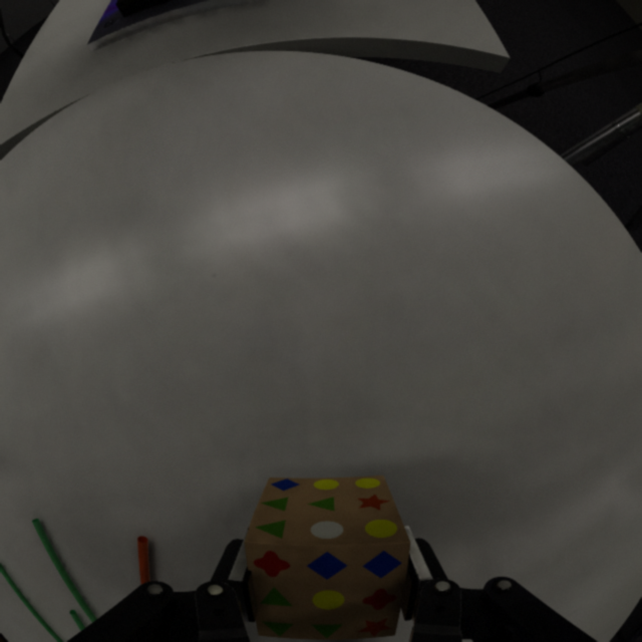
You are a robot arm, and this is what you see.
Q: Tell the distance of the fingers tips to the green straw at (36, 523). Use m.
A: 0.283
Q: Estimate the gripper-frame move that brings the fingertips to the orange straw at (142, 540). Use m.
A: 0.134 to the left, 0.063 down, 0.062 forward
